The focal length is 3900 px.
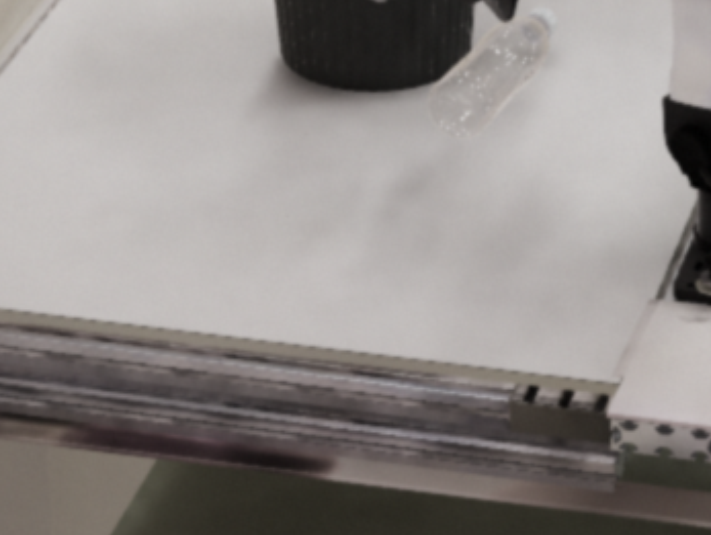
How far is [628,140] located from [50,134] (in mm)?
538

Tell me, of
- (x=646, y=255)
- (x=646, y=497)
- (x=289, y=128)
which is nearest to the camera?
(x=646, y=497)

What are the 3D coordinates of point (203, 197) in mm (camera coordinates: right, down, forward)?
(-137, -63, 3525)

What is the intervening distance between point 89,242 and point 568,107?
19.81 inches

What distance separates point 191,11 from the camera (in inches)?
152.43

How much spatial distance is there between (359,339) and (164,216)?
0.285 metres

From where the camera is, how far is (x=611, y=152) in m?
3.587

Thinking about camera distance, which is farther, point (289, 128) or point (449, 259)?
point (289, 128)

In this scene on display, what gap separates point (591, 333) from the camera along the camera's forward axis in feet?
10.815

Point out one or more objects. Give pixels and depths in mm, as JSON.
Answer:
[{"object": "unlabeled clear plastic bottle", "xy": [505, 52], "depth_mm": 3647}]

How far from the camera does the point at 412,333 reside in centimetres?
330.3

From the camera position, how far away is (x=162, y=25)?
3.844 m

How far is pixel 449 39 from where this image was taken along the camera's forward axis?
3706 mm

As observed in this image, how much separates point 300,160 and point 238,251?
17.8 centimetres

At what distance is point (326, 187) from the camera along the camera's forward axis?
353.7 cm

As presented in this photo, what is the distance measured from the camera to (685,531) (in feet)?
14.496

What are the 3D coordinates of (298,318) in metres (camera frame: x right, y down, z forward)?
(-0.049, 0.044, 3.328)

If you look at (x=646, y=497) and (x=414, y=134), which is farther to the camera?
(x=414, y=134)
